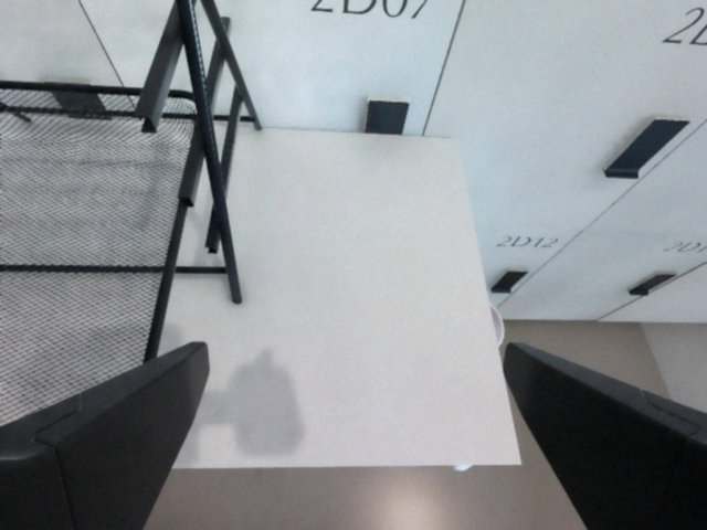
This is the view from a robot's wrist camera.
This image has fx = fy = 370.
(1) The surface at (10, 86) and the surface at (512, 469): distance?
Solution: approximately 122.1 centimetres
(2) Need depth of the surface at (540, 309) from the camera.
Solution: approximately 112.4 centimetres
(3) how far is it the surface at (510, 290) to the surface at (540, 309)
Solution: approximately 24.1 centimetres
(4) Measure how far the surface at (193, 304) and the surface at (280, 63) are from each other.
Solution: approximately 28.6 centimetres
